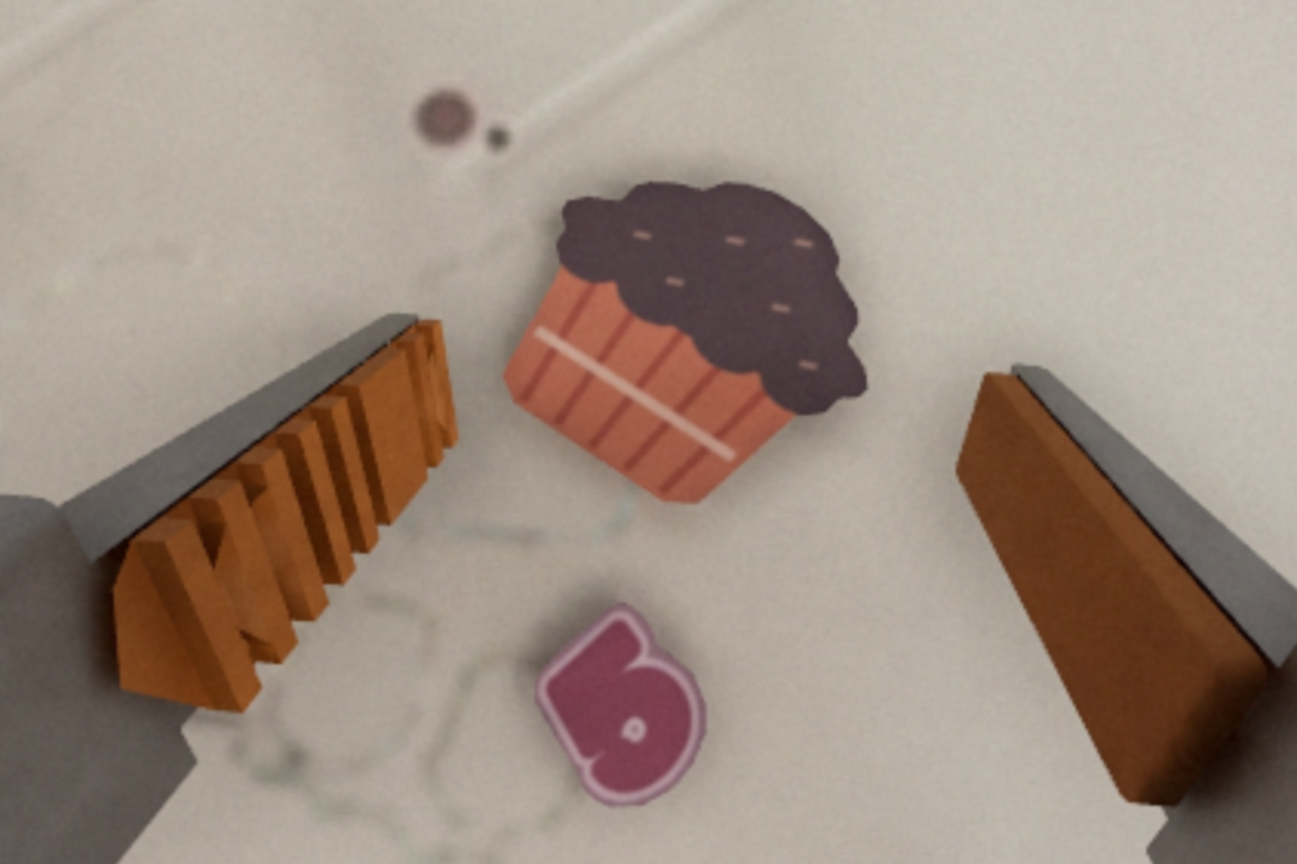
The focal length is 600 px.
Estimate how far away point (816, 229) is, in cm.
9.1
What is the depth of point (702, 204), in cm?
9.1
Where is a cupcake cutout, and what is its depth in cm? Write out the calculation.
Location: (754, 315)
Endpoints: (550, 285), (858, 396)
Span in pixels = √((858 - 550)² + (396 - 285)²) = 327 px
Real span ≈ 4.9 cm
Distance = focal length × real span / span in pixels = 600 × 4.9 / 327 = 9.0 cm
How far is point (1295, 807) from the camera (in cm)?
3.2
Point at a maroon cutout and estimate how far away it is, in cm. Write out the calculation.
Location: (619, 677)
Endpoints: (565, 648), (682, 780)
Span in pixels = √((682 - 565)² + (780 - 648)²) = 176 px
Real span ≈ 2.4 cm
Distance = focal length × real span / span in pixels = 600 × 2.4 / 176 = 8.2 cm
